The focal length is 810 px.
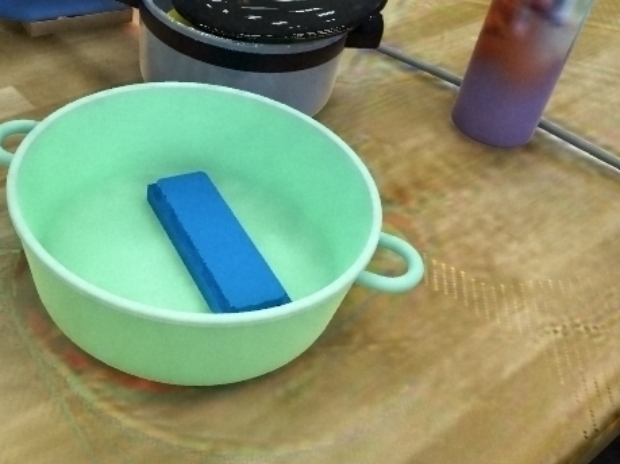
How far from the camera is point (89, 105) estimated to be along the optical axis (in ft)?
1.200

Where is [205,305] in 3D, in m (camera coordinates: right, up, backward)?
(-0.046, -0.032, -0.355)

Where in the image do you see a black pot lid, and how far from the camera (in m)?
(324, 4), 0.417 m

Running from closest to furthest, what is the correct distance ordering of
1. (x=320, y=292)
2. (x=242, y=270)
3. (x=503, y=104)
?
1. (x=320, y=292)
2. (x=242, y=270)
3. (x=503, y=104)

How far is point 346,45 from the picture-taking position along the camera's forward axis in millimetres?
462

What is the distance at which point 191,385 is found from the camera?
31.7 centimetres

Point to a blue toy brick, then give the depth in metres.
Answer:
(230, 263), 0.357 metres

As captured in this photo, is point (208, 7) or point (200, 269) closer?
point (200, 269)

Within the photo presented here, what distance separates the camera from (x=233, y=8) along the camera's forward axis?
415 mm

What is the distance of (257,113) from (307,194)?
0.046m

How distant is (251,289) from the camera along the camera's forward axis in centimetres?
34.8

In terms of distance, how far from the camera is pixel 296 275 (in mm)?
380

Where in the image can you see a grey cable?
(561,135)

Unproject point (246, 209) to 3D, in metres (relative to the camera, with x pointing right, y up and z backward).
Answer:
(-0.032, 0.011, -0.409)

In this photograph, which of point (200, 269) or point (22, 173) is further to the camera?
point (200, 269)

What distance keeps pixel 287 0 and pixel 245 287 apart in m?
0.159

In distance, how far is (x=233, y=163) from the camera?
41.0 centimetres

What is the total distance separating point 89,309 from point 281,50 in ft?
0.635

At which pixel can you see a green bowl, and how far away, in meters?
(84, 147), 0.373 meters

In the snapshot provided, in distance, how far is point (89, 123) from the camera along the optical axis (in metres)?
0.370

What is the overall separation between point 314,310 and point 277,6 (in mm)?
182
